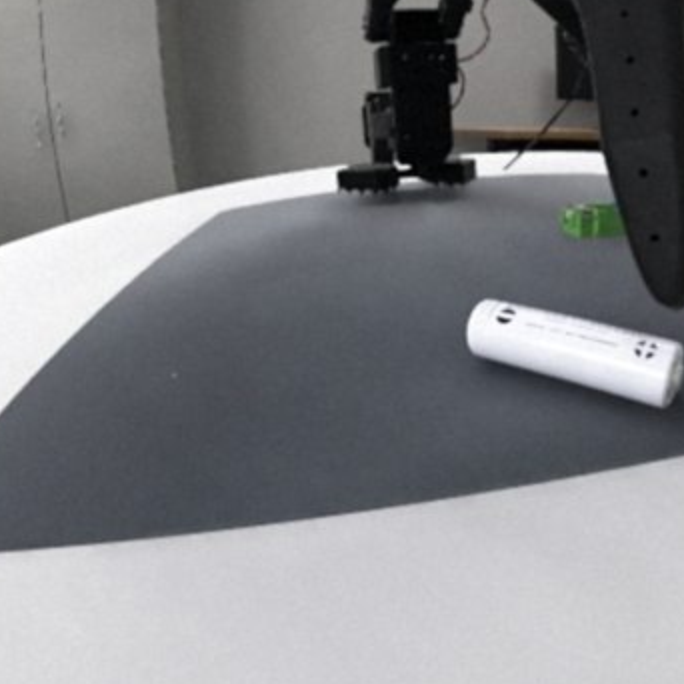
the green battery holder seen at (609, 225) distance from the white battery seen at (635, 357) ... 6.8 inches.
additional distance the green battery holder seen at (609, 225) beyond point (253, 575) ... 6.3 inches.
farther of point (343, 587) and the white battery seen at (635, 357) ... The white battery seen at (635, 357).
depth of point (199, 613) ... 2.8 inches.
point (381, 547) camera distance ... 3.1 inches.
